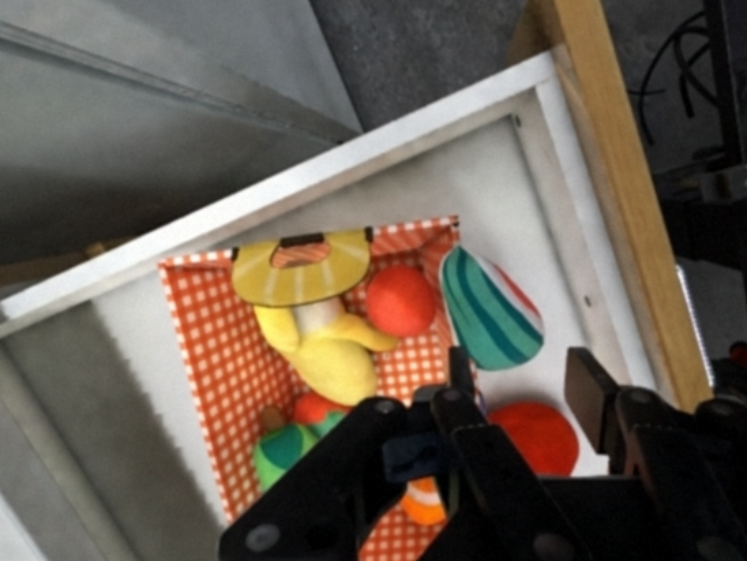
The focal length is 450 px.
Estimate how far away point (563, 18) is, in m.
0.20
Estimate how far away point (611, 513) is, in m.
0.09
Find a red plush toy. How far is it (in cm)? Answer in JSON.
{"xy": [402, 285], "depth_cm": 30.8}
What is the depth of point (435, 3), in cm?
95.2
